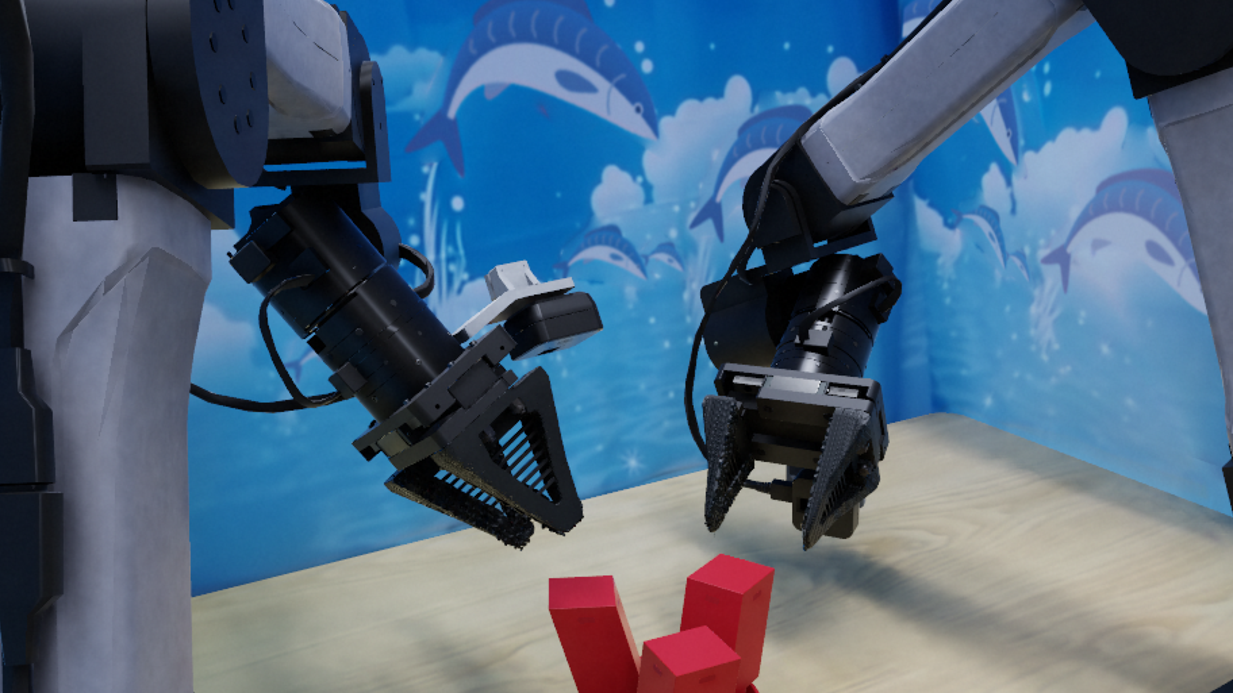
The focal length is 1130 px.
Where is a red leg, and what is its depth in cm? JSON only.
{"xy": [602, 653], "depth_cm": 59.4}
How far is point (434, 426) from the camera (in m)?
0.539
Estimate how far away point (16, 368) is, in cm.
25.3
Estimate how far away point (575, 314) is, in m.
0.581
